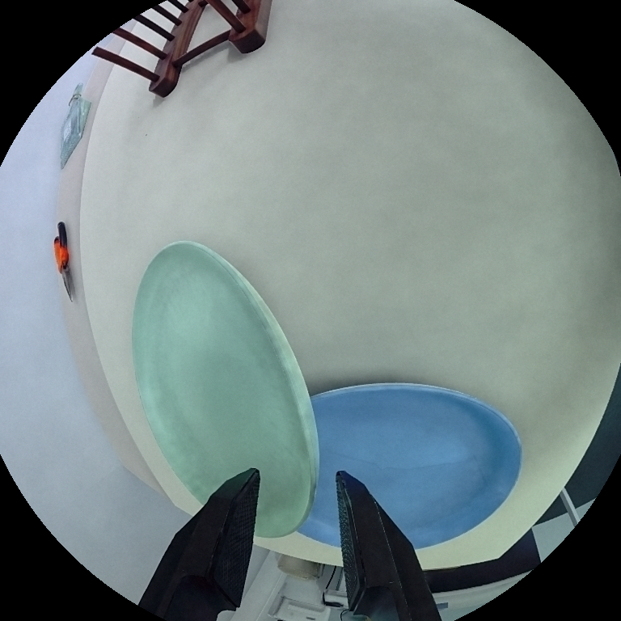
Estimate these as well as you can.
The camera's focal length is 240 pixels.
| the wooden dish rack at column 167, row 85 distance to camera (centimetres) | 11.5 |
| the green plate at column 200, row 393 camera depth (centimetres) | 14.3 |
| relative depth the spot at pixel column 174, row 226 wrt the spot at pixel column 531, row 360 (centimetres) | 5.3 |
| the spot at pixel column 524, row 462 observed depth (centimetres) | 10.2 |
| the spot at pixel column 275, row 559 distance to camera (centimetres) | 85.5 |
| the spot at pixel column 407, row 270 depth (from camera) (centimetres) | 11.0 |
| farther object (the spot at pixel column 385, row 189 | the spot at pixel column 183, row 468) | spot at pixel column 183, row 468 |
| the green plate at column 200, row 393–the wooden dish rack at column 167, row 85 distance (centimetres) | 27.1 |
